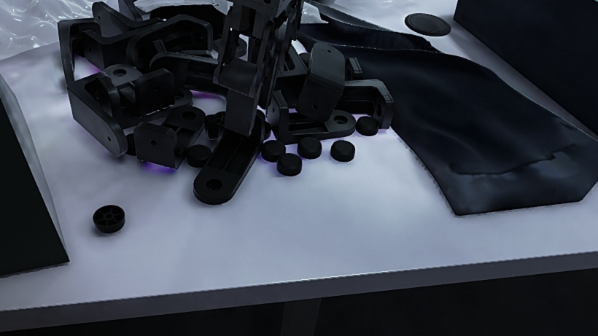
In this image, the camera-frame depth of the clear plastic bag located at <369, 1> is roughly 73.6 centimeters.
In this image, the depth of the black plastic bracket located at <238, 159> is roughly 48.7 centimeters.
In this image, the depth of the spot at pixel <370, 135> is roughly 53.5 centimeters.
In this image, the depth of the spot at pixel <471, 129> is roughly 54.6 centimeters.
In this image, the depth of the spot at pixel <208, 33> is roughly 57.8 centimeters.
